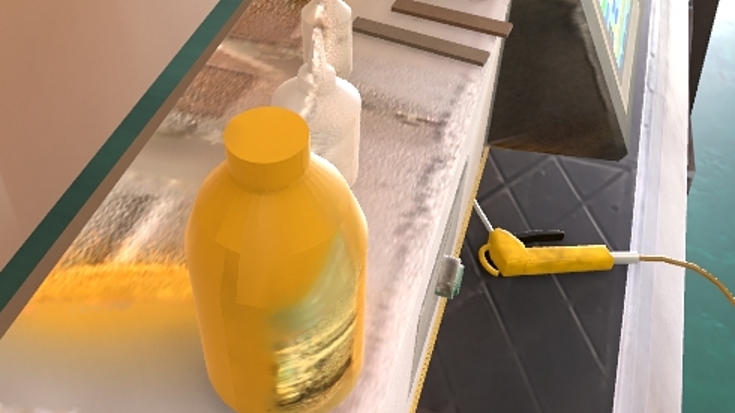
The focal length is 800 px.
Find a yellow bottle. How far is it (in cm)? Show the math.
Pixel: (248, 283)
Edges: (193, 297), (365, 282)
Size in the image = √((365 - 193)² + (297 - 282)²) = 173 px
Actual size ≈ 7.5 cm
Distance = focal length × actual size / size in the image = 800 × 7.5 / 173 = 34.7 cm
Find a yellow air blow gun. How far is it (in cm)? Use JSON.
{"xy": [533, 259], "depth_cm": 100.7}
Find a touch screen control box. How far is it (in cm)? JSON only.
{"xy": [554, 60], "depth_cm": 71.6}
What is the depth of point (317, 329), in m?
0.336
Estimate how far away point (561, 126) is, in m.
0.757
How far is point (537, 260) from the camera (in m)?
1.006
